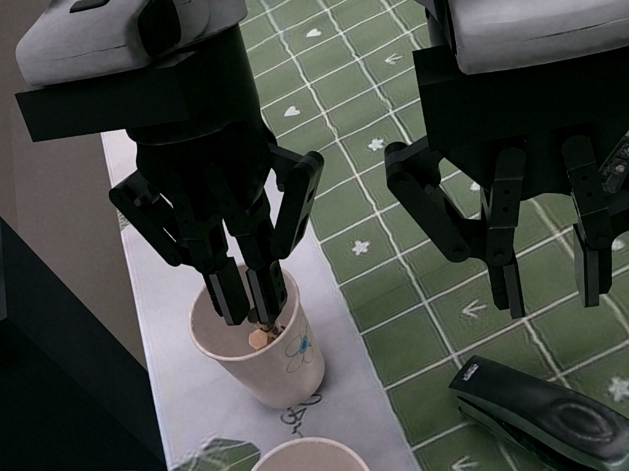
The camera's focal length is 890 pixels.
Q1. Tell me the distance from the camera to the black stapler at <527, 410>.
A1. Approximately 46.9 centimeters.

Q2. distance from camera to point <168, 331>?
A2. Approximately 67.4 centimeters.

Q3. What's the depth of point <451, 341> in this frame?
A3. Approximately 57.6 centimeters.

